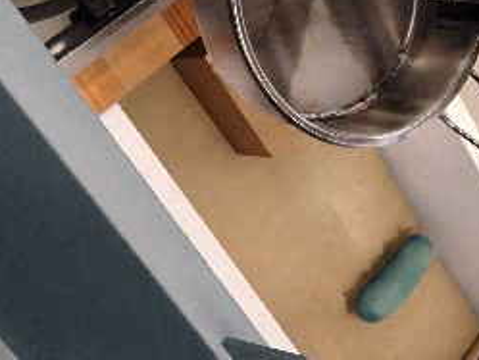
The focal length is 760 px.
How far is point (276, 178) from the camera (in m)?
0.44
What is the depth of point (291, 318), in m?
0.45
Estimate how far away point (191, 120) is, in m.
0.41
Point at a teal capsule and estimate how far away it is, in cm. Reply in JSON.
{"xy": [412, 251], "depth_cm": 47.7}
